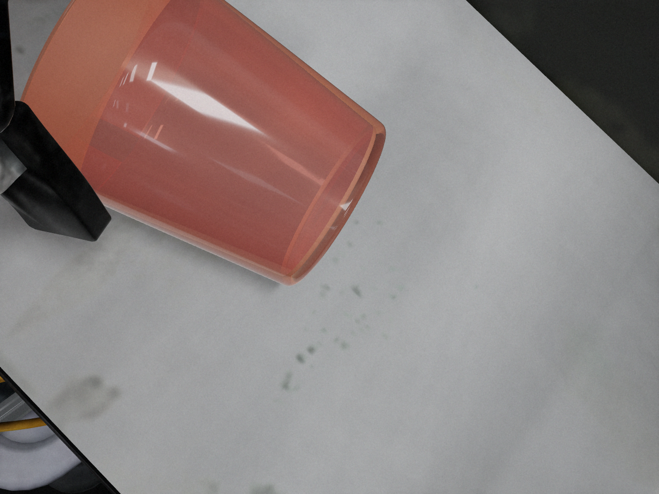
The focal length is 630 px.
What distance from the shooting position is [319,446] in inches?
7.68

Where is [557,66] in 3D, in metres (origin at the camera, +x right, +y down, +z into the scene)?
(0.103, -0.082, 0.285)

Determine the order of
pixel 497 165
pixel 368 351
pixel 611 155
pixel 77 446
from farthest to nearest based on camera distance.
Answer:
pixel 611 155 > pixel 497 165 > pixel 368 351 > pixel 77 446

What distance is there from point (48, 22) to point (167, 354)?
0.127 meters

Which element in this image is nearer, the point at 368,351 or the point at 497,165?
the point at 368,351

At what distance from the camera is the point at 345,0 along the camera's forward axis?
0.272m

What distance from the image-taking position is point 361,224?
231 millimetres

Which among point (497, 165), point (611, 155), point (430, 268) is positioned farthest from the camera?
point (611, 155)

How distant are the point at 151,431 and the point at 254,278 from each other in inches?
2.26

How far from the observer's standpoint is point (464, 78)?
0.905 feet

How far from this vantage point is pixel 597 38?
0.265m

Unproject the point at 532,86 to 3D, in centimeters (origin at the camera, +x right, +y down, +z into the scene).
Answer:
(9.2, -7.3, 28.7)

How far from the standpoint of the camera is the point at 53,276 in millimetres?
191

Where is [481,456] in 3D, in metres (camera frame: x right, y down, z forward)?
(0.050, 0.070, 0.210)

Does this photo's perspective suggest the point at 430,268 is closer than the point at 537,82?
Yes

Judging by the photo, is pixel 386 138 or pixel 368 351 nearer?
pixel 368 351

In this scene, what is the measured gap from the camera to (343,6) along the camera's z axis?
271mm

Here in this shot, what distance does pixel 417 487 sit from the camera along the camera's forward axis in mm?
199

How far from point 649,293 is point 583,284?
0.032 metres

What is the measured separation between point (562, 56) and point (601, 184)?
0.196 ft

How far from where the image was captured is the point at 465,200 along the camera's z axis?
0.250 metres

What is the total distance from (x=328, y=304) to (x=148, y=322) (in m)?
0.059
